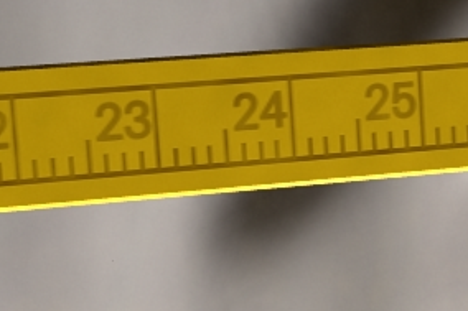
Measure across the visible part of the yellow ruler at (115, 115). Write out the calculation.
Actual span ≈ 2.5 cm
Endpoints: (112, 60), (121, 200)
Span in pixels = √((121 − 112)² + (200 − 60)²) = 140 px
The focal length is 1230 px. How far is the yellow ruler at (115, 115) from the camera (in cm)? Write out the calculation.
Depth = focal length × actual span ÷ span in pixels = 1230 × 2.5 ÷ 140 = 22.0 cm
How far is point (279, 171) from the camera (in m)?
0.225
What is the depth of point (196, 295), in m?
0.406
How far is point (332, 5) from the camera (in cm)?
41.0
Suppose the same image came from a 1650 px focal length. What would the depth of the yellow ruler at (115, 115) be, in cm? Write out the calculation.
Depth = focal length × actual span ÷ span in pixels = 1650 × 2.5 ÷ 140 = 29.5 cm
